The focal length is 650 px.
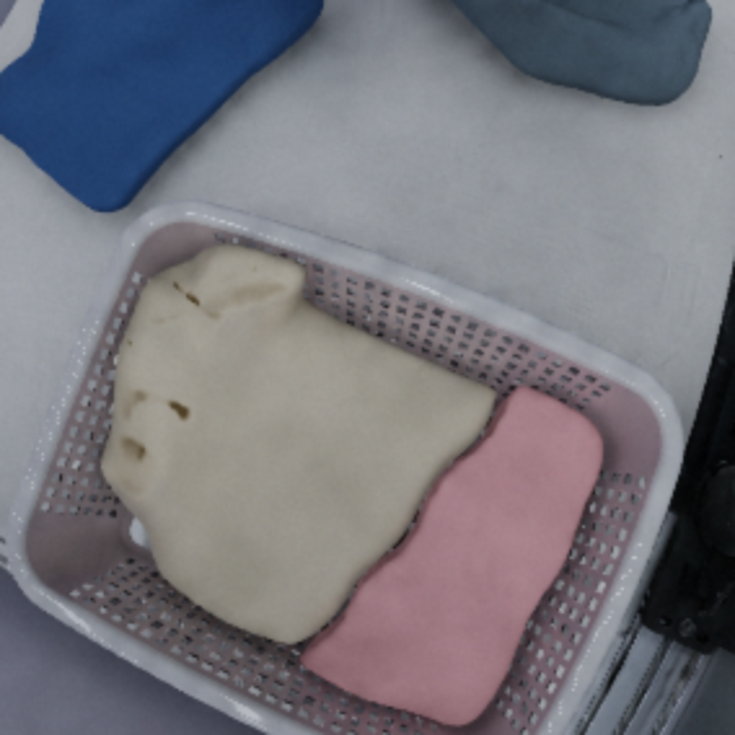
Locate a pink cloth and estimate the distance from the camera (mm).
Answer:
[394,630], 380 mm

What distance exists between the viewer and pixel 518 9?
1.415 feet

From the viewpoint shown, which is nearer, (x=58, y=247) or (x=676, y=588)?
(x=676, y=588)

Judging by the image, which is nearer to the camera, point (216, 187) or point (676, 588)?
point (676, 588)

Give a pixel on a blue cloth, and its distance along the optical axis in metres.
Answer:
(109,84), 0.466 metres

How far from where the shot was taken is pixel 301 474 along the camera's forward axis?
1.304 ft

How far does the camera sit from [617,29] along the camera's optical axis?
44.2cm

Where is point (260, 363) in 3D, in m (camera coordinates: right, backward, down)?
(-0.067, -0.399, -0.002)

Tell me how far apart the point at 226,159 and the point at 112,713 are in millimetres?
421

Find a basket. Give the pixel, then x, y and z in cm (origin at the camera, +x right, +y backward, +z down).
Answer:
(32, 539), at (-20.4, -35.1, 10.6)

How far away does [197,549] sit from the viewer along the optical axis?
15.51 inches

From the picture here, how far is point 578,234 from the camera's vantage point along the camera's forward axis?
0.471m

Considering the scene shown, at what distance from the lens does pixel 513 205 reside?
475 mm

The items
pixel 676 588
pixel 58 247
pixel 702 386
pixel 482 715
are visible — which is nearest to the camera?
pixel 482 715

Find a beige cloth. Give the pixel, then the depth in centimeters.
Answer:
(311, 451), 40.3 centimeters

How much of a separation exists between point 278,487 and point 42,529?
0.502 feet

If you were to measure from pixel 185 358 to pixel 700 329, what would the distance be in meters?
0.375

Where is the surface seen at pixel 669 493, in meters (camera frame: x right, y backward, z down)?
(0.173, -0.337, 0.063)

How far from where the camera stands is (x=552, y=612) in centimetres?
37.5

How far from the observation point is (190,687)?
324 mm

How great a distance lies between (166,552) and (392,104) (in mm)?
377
